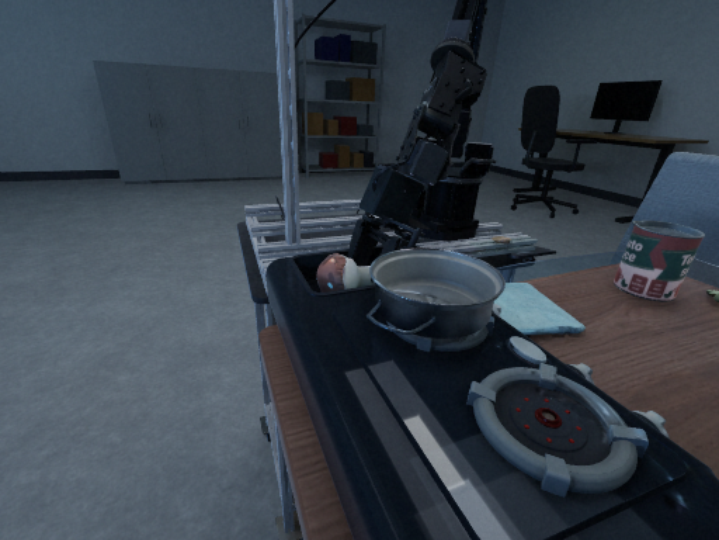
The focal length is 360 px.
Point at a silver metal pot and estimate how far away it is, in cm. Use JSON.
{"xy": [447, 298], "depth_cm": 29.6}
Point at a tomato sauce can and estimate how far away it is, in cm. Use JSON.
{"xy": [646, 255], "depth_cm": 42.4}
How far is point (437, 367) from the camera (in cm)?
23.6
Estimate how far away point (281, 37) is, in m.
0.438
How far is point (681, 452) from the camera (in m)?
0.186
